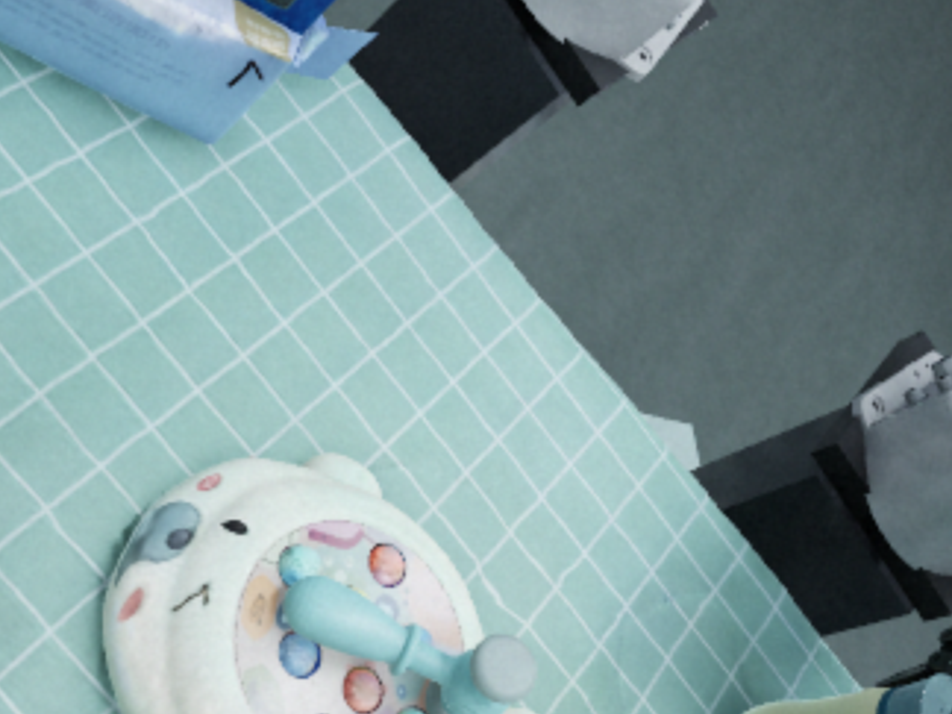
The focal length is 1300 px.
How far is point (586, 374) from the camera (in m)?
0.904
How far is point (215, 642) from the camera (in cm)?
62.3
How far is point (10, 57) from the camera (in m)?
0.713
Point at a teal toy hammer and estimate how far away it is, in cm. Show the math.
Location: (459, 709)
Opposite edges: (288, 623), (525, 698)
Apparent span = √((525 - 288)² + (698 - 623)²) = 249 px
True span ≈ 12.1 cm
Depth = focal length · true span / apparent span = 1300 · 12.1 / 249 = 63.2 cm
